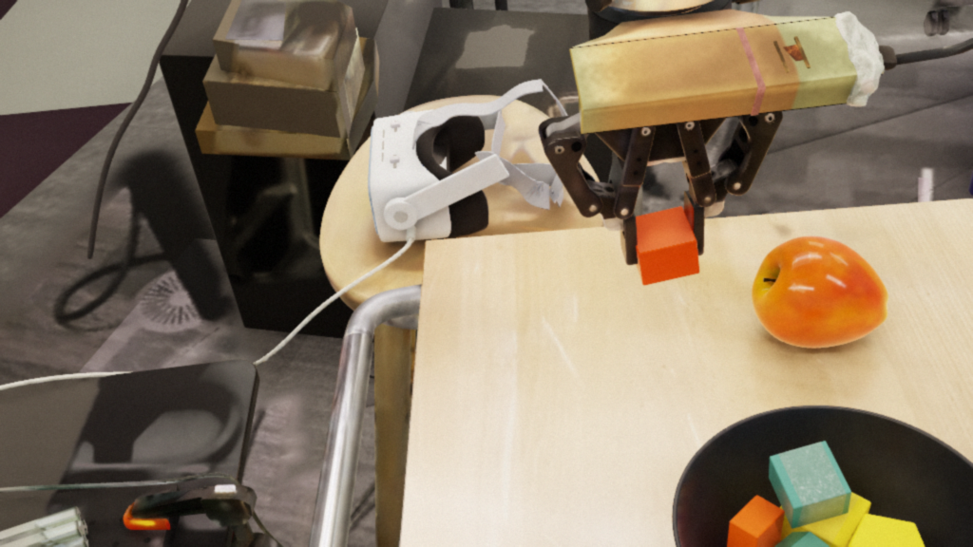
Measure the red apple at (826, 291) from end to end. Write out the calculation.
True size ~ 8.9 cm
Endpoints: (751, 291), (887, 291)
Size in the image = 887 - 751 = 136 px
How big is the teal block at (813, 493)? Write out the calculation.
True size ~ 4.0 cm
Endpoints: (798, 448), (822, 520)
Size in the image = sqrt((822 - 798)**2 + (520 - 448)**2) = 76 px
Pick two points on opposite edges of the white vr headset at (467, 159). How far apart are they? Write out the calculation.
True size ~ 13.1 cm
Endpoints: (454, 103), (485, 228)
Size in the image = sqrt((485 - 454)**2 + (228 - 103)**2) = 129 px
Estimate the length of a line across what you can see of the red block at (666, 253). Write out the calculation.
True size ~ 4.4 cm
Endpoints: (656, 211), (672, 279)
Size in the image = sqrt((672 - 656)**2 + (279 - 211)**2) = 70 px
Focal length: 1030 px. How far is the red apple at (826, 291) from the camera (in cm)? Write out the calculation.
Distance from the camera = focal length * true size / size in the image = 1030 * 8.9 / 136 = 67.4 cm
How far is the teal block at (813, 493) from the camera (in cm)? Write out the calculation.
Distance from the camera = focal length * true size / size in the image = 1030 * 4.0 / 76 = 54.2 cm
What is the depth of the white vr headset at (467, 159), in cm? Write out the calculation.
Distance from the camera = focal length * true size / size in the image = 1030 * 13.1 / 129 = 104.6 cm
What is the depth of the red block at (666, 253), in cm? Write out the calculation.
Distance from the camera = focal length * true size / size in the image = 1030 * 4.4 / 70 = 64.7 cm
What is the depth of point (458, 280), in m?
0.822
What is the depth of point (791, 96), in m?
0.474
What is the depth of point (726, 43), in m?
0.476
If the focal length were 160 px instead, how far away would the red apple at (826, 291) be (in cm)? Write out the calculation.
Distance from the camera = focal length * true size / size in the image = 160 * 8.9 / 136 = 10.5 cm
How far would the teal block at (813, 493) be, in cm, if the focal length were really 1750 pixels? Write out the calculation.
Distance from the camera = focal length * true size / size in the image = 1750 * 4.0 / 76 = 92.1 cm
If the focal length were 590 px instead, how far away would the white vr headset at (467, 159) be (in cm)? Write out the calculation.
Distance from the camera = focal length * true size / size in the image = 590 * 13.1 / 129 = 59.9 cm
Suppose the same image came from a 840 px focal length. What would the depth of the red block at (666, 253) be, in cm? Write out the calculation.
Distance from the camera = focal length * true size / size in the image = 840 * 4.4 / 70 = 52.8 cm
